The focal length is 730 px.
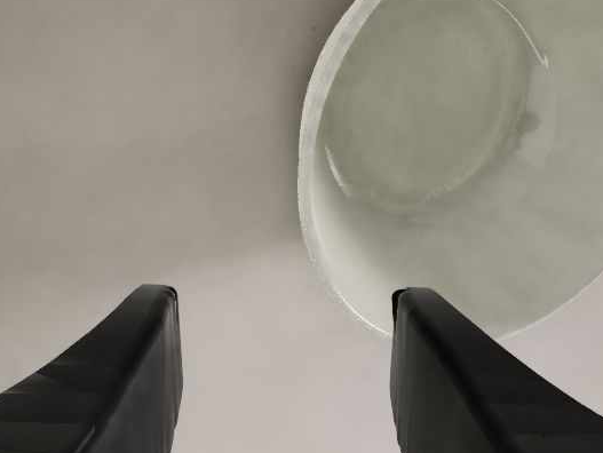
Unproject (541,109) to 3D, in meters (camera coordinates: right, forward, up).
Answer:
(0.083, 0.255, 0.041)

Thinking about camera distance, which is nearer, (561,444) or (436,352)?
(561,444)

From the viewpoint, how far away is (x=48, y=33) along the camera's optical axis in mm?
191

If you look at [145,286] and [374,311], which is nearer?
[145,286]

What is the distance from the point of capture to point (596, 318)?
338mm

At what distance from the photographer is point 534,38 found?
0.244 metres

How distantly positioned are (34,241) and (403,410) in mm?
140

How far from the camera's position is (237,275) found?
247 mm

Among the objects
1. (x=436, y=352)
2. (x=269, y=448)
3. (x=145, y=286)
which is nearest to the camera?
(x=436, y=352)

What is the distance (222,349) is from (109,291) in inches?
1.92

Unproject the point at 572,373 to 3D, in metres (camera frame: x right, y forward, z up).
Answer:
(0.128, 0.348, -0.070)

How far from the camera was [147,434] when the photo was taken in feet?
0.313

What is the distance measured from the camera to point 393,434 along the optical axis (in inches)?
12.36

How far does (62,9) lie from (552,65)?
15.7 cm

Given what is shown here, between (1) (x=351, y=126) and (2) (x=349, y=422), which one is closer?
(1) (x=351, y=126)

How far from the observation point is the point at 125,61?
0.202 meters

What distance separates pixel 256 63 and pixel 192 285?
0.248 feet

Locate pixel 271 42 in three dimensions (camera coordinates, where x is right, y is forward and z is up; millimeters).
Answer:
(-9, 217, 55)

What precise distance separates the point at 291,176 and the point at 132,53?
0.216ft

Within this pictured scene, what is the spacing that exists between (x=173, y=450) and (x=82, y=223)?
3.90 inches

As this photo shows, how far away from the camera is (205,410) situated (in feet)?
0.872

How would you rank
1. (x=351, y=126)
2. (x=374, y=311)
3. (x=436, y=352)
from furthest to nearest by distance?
(x=351, y=126)
(x=374, y=311)
(x=436, y=352)

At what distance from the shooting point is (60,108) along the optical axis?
200 millimetres
